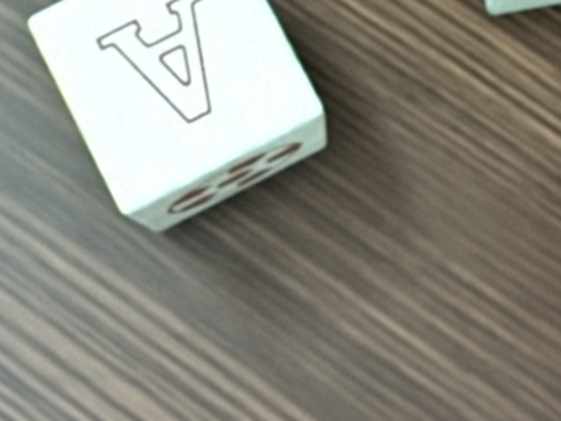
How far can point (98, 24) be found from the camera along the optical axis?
0.541 ft

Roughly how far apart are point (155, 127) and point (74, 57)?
0.047 ft

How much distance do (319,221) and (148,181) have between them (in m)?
0.04

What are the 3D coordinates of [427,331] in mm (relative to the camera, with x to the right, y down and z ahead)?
(23, 19, 191)

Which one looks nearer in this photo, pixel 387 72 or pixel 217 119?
pixel 217 119

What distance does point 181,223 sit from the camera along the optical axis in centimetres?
19.4

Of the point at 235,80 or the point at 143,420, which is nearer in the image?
the point at 235,80

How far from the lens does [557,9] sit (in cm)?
19.5

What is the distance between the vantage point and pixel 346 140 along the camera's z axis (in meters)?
0.20

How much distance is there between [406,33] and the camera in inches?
7.70

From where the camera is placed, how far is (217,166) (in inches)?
6.41

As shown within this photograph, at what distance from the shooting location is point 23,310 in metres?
0.19

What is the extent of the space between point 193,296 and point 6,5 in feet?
0.18

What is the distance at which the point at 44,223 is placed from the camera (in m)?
0.20

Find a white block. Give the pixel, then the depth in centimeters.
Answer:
(164,90), 16.4 centimeters

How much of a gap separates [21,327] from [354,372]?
0.171 feet

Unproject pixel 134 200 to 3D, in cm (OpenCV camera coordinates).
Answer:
(-1.9, -0.1, 16.3)

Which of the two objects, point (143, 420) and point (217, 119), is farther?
point (143, 420)
